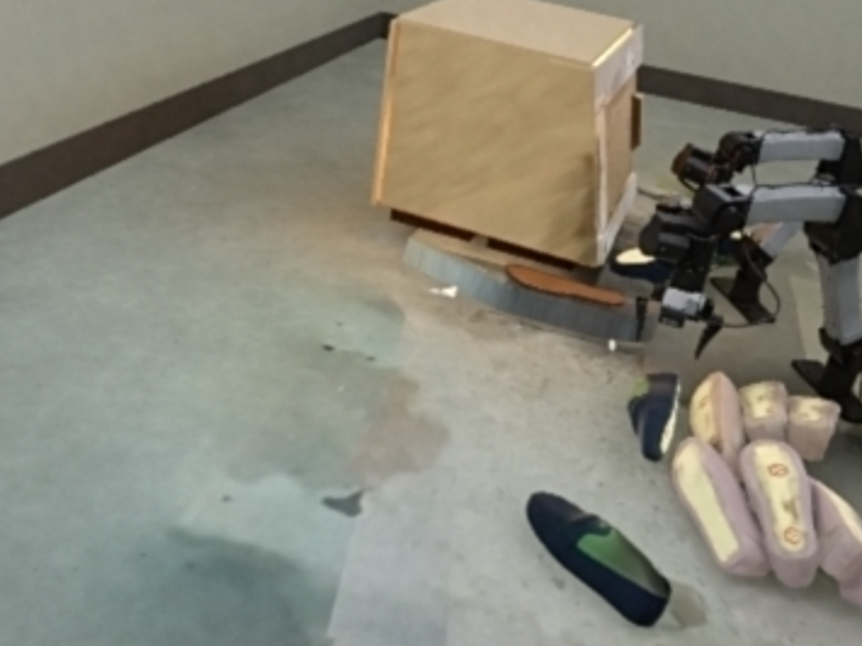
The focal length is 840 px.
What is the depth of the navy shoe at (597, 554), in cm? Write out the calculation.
Actual size ≈ 23.3 cm
Endpoints: (529, 498), (664, 609)
Apparent size = √((664 - 529)² + (609 - 498)²) = 175 px
Depth = focal length · actual size / apparent size = 840 · 23.3 / 175 = 111.8 cm
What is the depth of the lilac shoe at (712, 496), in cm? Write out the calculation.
Actual size ≈ 23.9 cm
Endpoints: (682, 442), (757, 575)
Apparent size = √((757 - 682)² + (575 - 442)²) = 153 px
Depth = focal length · actual size / apparent size = 840 · 23.9 / 153 = 131.2 cm
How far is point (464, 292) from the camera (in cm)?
180.8
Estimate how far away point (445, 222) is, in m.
1.855
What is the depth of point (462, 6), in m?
1.863
